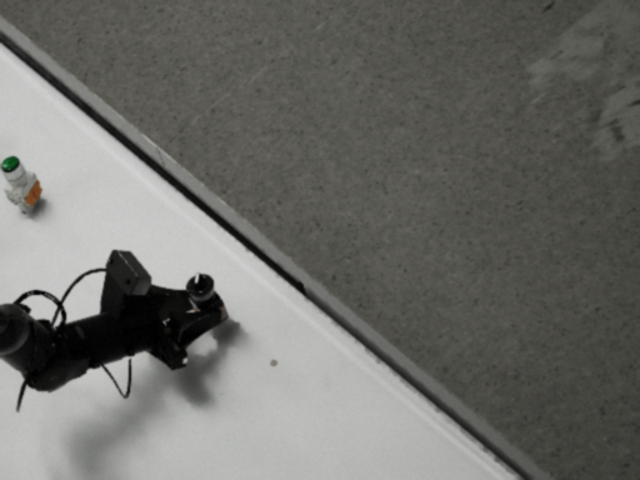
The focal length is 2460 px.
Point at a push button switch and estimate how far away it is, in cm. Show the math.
Location: (25, 190)
Opposite edges: (7, 196), (31, 172)
Size in pixels = √((31 - 7)² + (196 - 172)²) = 34 px
True size ≈ 4.2 cm
Depth = focal length × true size / size in pixels = 2460 × 4.2 / 34 = 303.9 cm
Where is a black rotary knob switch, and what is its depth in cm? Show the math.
Location: (199, 299)
Opposite edges: (192, 305), (217, 293)
Size in pixels = √((217 - 192)² + (305 - 293)²) = 28 px
True size ≈ 3.2 cm
Depth = focal length × true size / size in pixels = 2460 × 3.2 / 28 = 281.1 cm
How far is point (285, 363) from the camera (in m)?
2.83
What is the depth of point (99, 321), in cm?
275.9
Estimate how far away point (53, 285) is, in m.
2.98
